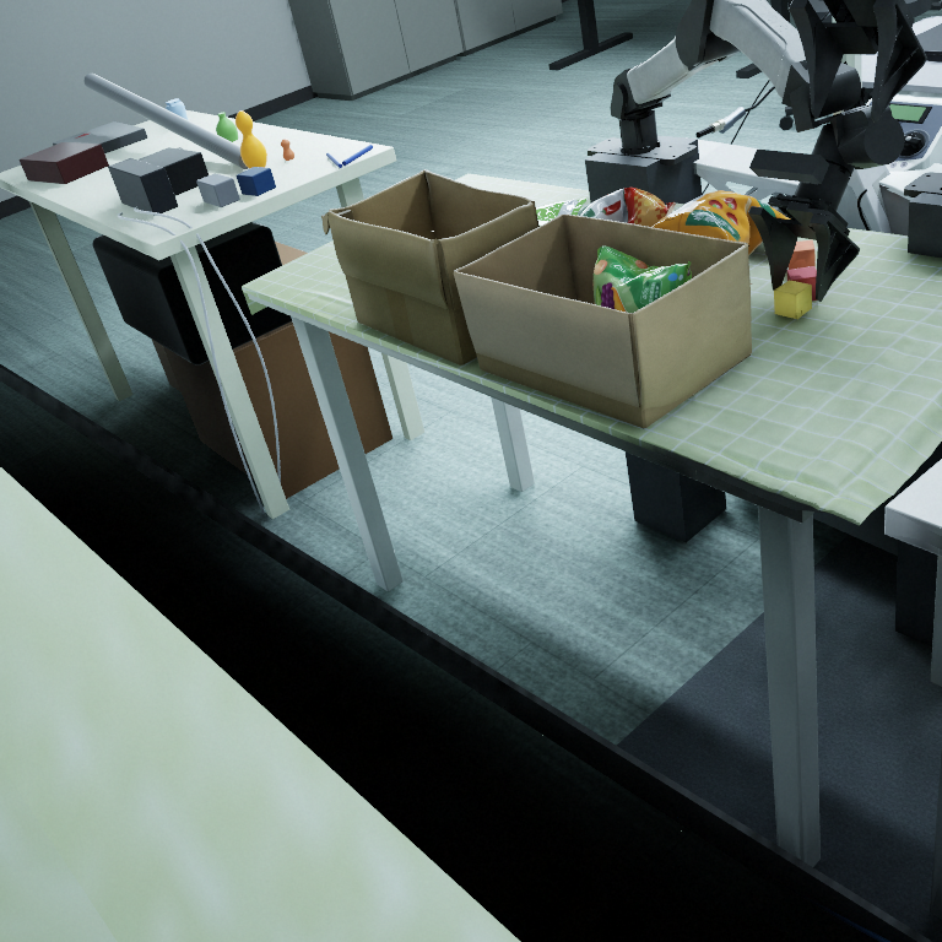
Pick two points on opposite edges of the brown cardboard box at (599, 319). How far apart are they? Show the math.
Actual size ≈ 37.1 cm
Edge pixels: (460, 296), (751, 345)
Size in pixels = √((751 - 460)² + (345 - 296)²) = 295 px
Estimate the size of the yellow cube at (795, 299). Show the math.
Actual size ≈ 4.8 cm
Edge pixels: (774, 299), (811, 299)
Size in pixels = 811 - 774 = 37 px
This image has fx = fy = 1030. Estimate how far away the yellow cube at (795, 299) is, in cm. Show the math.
Distance from the camera = focal length × actual size / size in pixels = 1030 × 4.8 / 37 = 133.6 cm
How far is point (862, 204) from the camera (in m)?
1.687
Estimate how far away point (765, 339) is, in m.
1.323
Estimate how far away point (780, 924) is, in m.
1.430
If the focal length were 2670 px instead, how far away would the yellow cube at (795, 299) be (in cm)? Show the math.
Distance from the camera = focal length × actual size / size in pixels = 2670 × 4.8 / 37 = 346.4 cm
